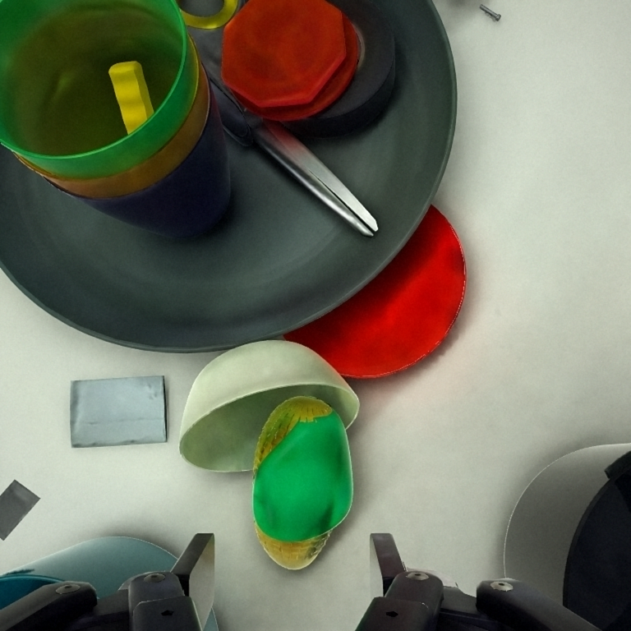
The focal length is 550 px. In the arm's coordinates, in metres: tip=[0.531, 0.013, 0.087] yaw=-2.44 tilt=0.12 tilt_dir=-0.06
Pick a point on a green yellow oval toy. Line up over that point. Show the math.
Green yellow oval toy: pixel (301, 465)
Where the gripper would land: (310, 524)
Offset right in the picture ≈ -0.003 m
Offset up in the picture ≈ 0.026 m
Picture right, in the arm's axes = (cos(yaw), sin(yaw)) = (cos(-2.44), sin(-2.44)) = (-0.764, -0.645)
Picture up, in the arm's axes = (-sin(yaw), cos(yaw)) = (0.645, -0.764)
Move = offset right · picture right + offset up · picture up = -0.003 · (-0.764, -0.645) + 0.026 · (0.645, -0.764) = (0.019, -0.018) m
Goal = tip + move = (0.531, 0.013) + (0.019, -0.018) = (0.550, -0.005) m
Length of the move = √(0.019² + (-0.018)²) = 0.026 m
Already lined up (within 0.02 m)? 0.026 ≥ 0.02, so no
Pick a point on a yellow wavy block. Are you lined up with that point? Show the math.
Yellow wavy block: pixel (140, 112)
Where the gripper would land: (310, 524)
Offset right in the picture ≈ -0.068 m
Offset up in the picture ≈ 0.173 m
Picture right, in the arm's axes = (cos(yaw), sin(yaw)) = (cos(-2.44), sin(-2.44)) = (-0.764, -0.645)
Picture up, in the arm's axes = (-sin(yaw), cos(yaw)) = (0.645, -0.764)
Move = offset right · picture right + offset up · picture up = -0.068 · (-0.764, -0.645) + 0.173 · (0.645, -0.764) = (0.164, -0.088) m
Goal = tip + move = (0.531, 0.013) + (0.164, -0.088) = (0.695, -0.075) m
Length of the move = √(0.164² + (-0.088)²) = 0.186 m
Lined up (within 0.02 m)? 0.186 ≥ 0.02, so no
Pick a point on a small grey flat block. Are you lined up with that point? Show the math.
Small grey flat block: pixel (125, 400)
Where the gripper would land: (310, 524)
Offset right in the picture ≈ -0.102 m
Offset up in the picture ≈ 0.053 m
Picture right, in the arm's axes = (cos(yaw), sin(yaw)) = (cos(-2.44), sin(-2.44)) = (-0.764, -0.645)
Picture up, in the arm's axes = (-sin(yaw), cos(yaw)) = (0.645, -0.764)
Move = offset right · picture right + offset up · picture up = -0.102 · (-0.764, -0.645) + 0.053 · (0.645, -0.764) = (0.112, 0.025) m
Goal = tip + move = (0.531, 0.013) + (0.112, 0.025) = (0.643, 0.038) m
Length of the move = √(0.112² + 0.025²) = 0.115 m
Lined up (within 0.02 m)? 0.115 ≥ 0.02, so no
